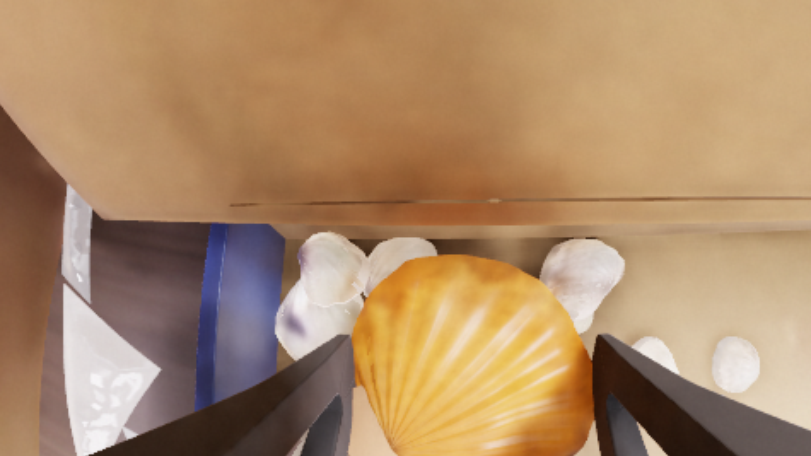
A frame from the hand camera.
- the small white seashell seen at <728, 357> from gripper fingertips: 3.6 in
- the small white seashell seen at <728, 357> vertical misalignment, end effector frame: down 0.9 in
